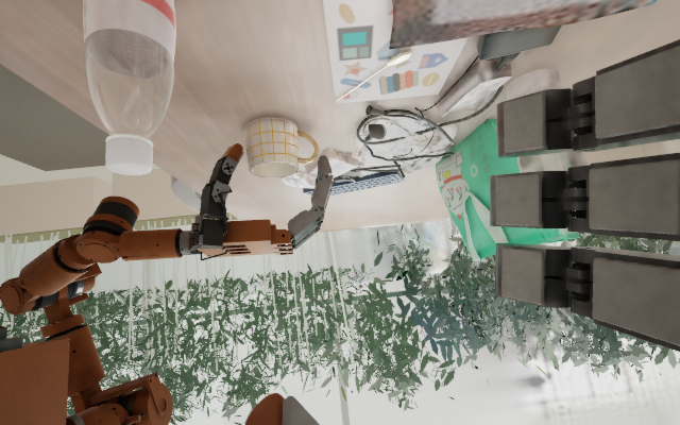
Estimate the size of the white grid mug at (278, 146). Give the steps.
Real size ≈ 11.5 cm
Opposite edges: (246, 150), (316, 142)
Apparent size = √((316 - 246)² + (150 - 142)²) = 70 px
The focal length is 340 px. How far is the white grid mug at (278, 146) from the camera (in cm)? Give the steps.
Depth = focal length · real size / apparent size = 340 · 11.5 / 70 = 55.9 cm
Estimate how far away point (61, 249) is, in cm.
59.4
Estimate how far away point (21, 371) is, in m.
0.455
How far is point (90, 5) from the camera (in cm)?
23.8
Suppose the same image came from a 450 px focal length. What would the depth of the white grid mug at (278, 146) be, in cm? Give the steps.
Depth = focal length · real size / apparent size = 450 · 11.5 / 70 = 73.9 cm
